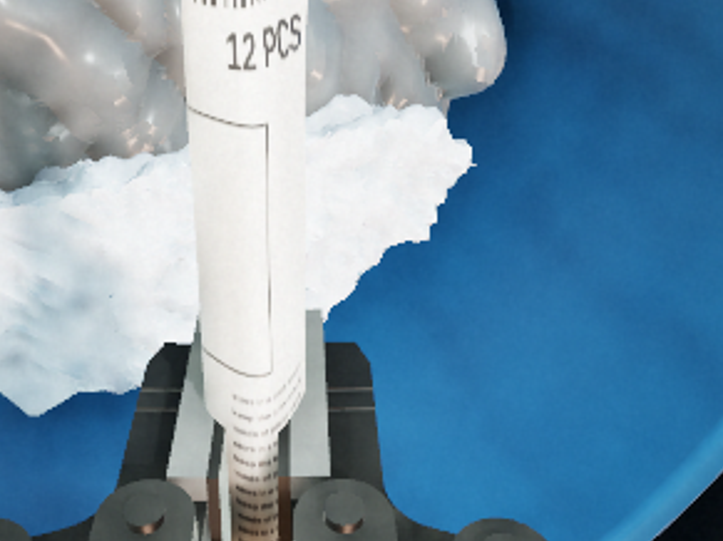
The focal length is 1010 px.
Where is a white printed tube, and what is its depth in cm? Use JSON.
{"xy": [249, 361], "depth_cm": 12.7}
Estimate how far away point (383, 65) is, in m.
0.34
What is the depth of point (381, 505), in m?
0.12
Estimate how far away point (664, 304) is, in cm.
29.0
